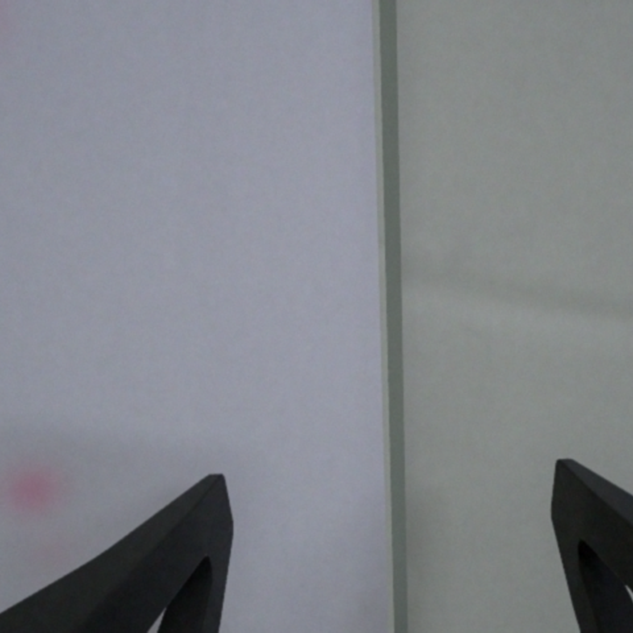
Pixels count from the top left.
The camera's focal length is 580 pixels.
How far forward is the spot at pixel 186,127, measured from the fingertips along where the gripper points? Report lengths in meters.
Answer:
approx. 0.045 meters
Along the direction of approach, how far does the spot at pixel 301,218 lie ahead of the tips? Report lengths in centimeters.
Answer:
approx. 4.7 centimeters
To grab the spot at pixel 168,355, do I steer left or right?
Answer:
left
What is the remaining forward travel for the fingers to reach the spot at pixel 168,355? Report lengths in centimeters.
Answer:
approx. 3.1 centimeters
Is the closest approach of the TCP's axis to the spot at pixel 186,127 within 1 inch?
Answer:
nope
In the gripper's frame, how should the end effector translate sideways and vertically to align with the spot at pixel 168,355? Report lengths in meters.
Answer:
0.050 meters to the left, then 0.013 meters up
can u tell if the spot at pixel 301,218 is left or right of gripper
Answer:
left
